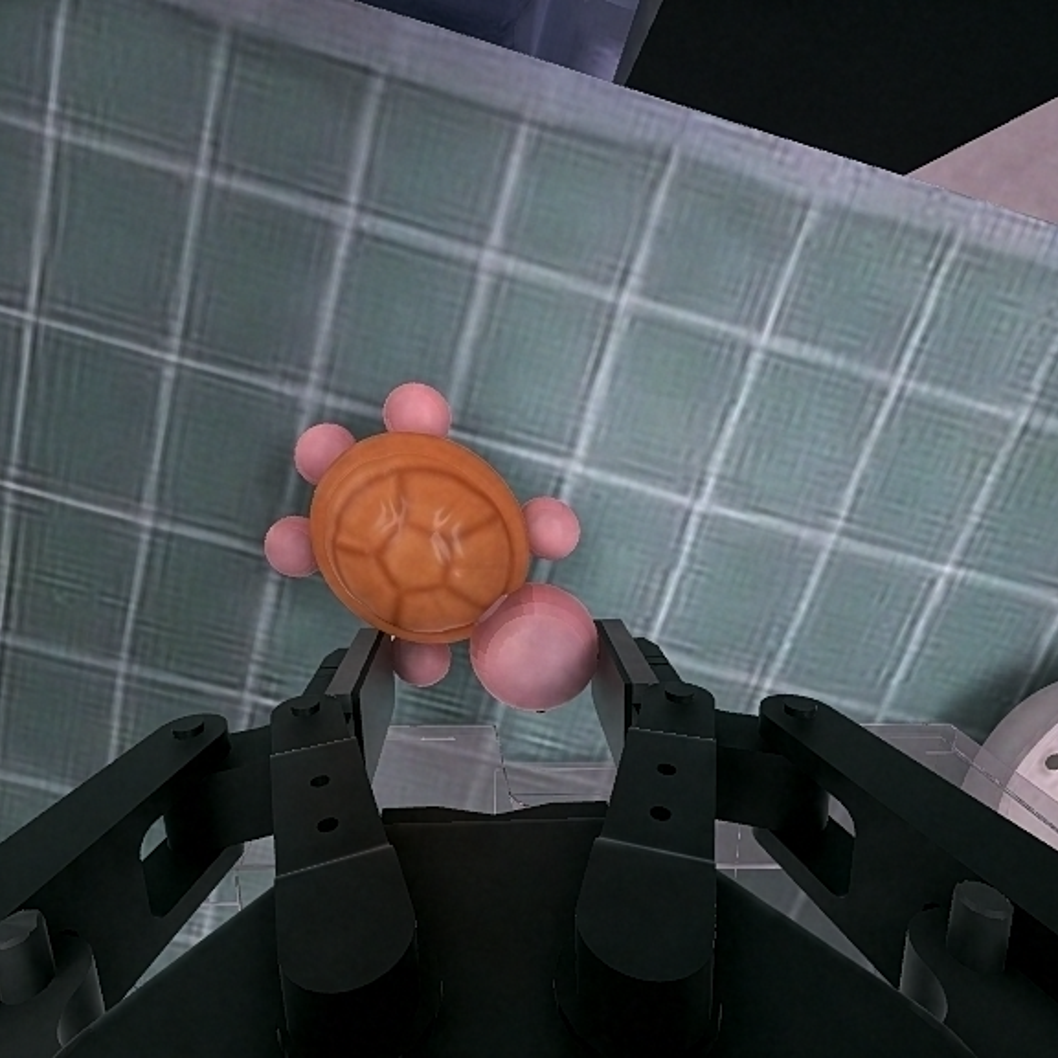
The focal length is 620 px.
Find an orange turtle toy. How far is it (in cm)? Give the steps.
Location: (405, 557)
Opposite edges: (304, 433), (587, 684)
Span in pixels = sqrt((587 - 304)^2 + (684 - 433)^2) = 378 px
Actual span: about 8.4 cm
Depth = focal length * actual span / span in pixels = 620 * 8.4 / 378 = 13.8 cm
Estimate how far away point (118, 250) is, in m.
0.17
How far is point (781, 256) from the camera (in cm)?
16.5
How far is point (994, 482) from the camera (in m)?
0.18
